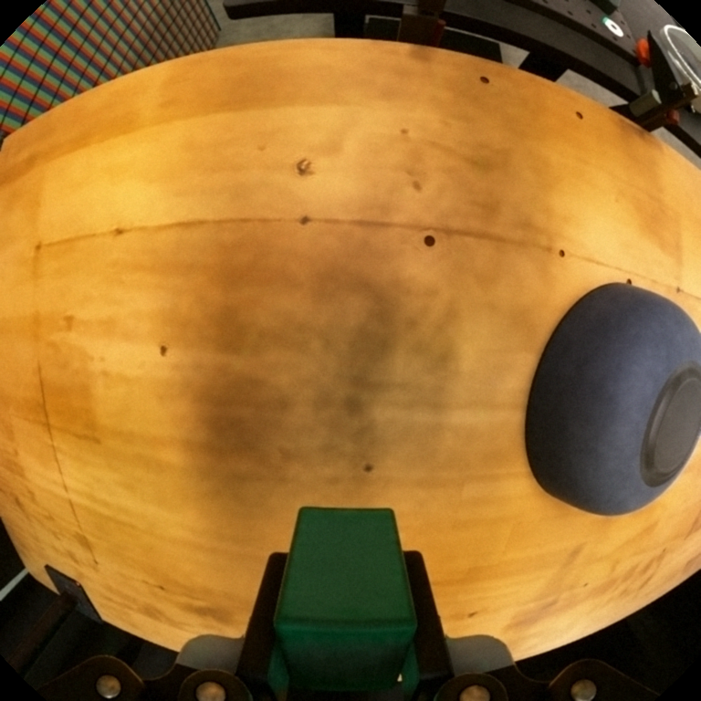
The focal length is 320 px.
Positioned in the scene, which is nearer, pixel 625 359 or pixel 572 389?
pixel 625 359

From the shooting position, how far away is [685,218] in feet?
0.512

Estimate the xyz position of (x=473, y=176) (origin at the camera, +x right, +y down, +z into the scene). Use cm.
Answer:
(7.2, -10.2, 15.9)

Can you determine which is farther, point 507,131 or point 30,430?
point 30,430

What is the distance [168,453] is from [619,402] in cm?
26.8

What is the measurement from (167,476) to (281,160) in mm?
217

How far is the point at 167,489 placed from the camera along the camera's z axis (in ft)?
0.614

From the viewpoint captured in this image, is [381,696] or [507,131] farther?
[381,696]

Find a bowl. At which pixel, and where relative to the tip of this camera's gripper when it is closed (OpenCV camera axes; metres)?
(596, 379), offset (0.128, -0.045, 0.060)

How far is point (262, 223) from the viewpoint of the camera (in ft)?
0.535

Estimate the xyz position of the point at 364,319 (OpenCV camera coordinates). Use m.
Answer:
(0.008, -0.016, 0.171)

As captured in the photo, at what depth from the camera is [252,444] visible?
0.181 metres

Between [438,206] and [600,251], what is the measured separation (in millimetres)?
121

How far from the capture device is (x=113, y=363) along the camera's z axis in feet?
0.572

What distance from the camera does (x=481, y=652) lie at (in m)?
0.037

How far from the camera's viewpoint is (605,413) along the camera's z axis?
0.407 feet

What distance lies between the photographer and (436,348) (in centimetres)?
17.3

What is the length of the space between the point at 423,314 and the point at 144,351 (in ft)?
0.560

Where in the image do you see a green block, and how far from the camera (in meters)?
(329, 576), 0.053 meters
